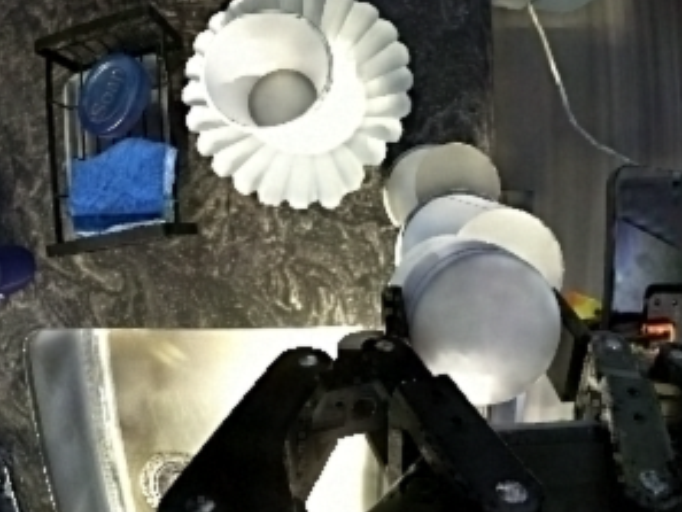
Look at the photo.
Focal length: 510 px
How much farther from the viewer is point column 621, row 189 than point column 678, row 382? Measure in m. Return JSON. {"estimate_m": 0.395}
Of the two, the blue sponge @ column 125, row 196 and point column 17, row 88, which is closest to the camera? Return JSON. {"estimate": "blue sponge @ column 125, row 196"}
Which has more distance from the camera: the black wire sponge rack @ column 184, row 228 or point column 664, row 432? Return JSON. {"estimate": "black wire sponge rack @ column 184, row 228"}
